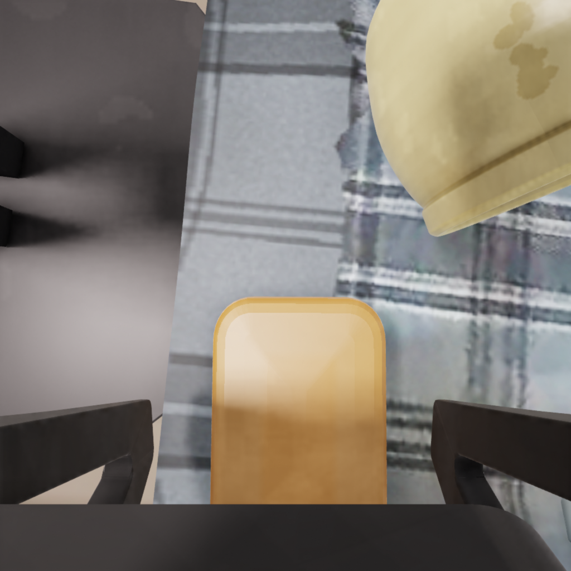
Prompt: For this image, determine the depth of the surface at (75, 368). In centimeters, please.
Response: 61.3 cm

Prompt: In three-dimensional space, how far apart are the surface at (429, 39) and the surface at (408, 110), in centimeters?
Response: 1.2 cm

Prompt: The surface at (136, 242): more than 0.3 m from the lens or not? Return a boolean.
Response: true

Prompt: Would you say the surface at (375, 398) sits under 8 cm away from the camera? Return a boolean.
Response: false

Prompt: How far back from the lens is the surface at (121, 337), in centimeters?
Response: 61.7 cm

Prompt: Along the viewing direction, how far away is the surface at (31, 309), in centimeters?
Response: 61.8 cm

